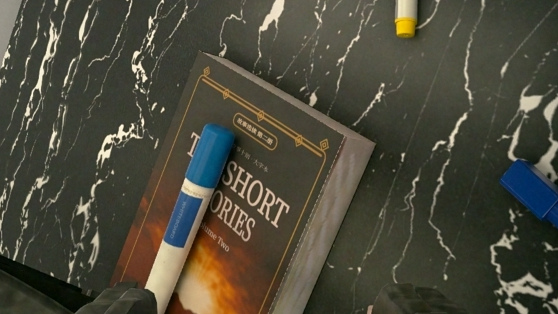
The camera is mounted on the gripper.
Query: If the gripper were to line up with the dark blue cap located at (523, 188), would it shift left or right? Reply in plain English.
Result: right
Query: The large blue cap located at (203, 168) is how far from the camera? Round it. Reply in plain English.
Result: It's 37 cm away.
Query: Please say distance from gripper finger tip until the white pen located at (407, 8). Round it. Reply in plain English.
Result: About 25 cm straight-line.
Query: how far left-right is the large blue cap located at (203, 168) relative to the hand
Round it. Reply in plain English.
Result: Should be 4 cm to the left.
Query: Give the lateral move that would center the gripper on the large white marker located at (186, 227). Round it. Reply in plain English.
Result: My estimate is 5 cm to the left.
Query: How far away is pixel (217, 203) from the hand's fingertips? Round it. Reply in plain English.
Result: 28 cm.
